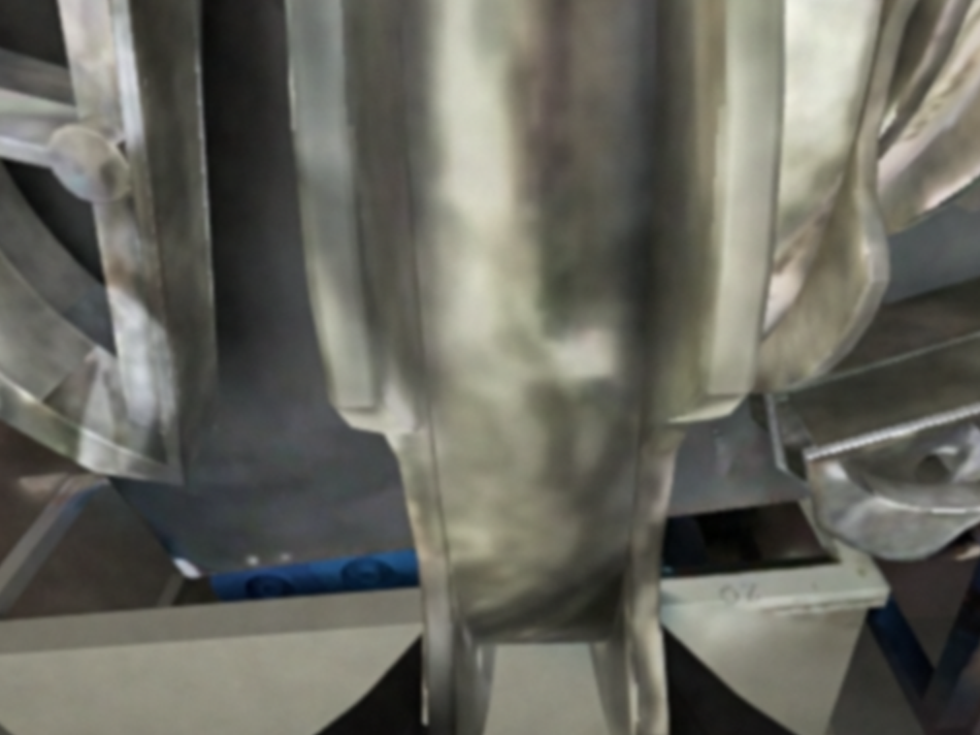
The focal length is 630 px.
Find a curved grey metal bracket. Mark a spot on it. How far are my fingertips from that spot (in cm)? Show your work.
Where the fingertips would meet: at (544, 640), depth ≈ 11.3 cm
Curved grey metal bracket: at (518, 252), depth ≈ 5.8 cm
Forward = object depth − fingertip depth = 5.8 − 11.3 = -5.5 cm
Right of the fingertips ≈ -0.6 cm
Down from the fingertips ≈ -5.6 cm
Straight-line distance = √(forward² + right² + down²) = √((-5.5)² + (-0.6)² + (-5.6)²) = 7.9 cm
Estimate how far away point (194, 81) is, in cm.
14.5
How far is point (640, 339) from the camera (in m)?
0.060
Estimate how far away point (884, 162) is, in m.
0.142
